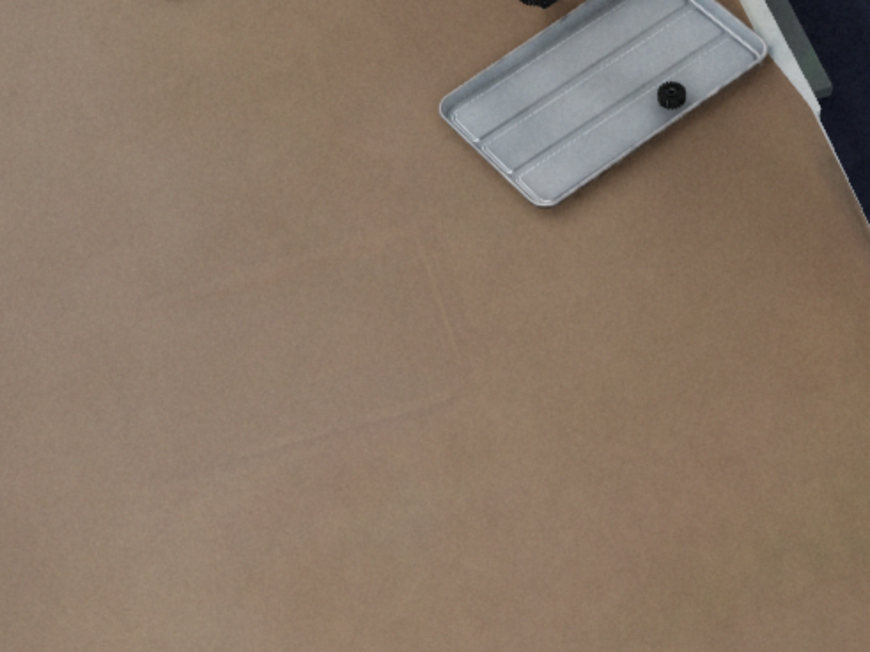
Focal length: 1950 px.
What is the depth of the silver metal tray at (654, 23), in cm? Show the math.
Actual span ≈ 23.8 cm
Opposite edges: (487, 161), (719, 2)
Span in pixels = √((719 - 487)² + (161 - 2)²) = 281 px
Depth = focal length · actual span / span in pixels = 1950 · 23.8 / 281 = 165.2 cm
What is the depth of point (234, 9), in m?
1.660
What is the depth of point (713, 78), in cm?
154.7
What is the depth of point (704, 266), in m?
1.451
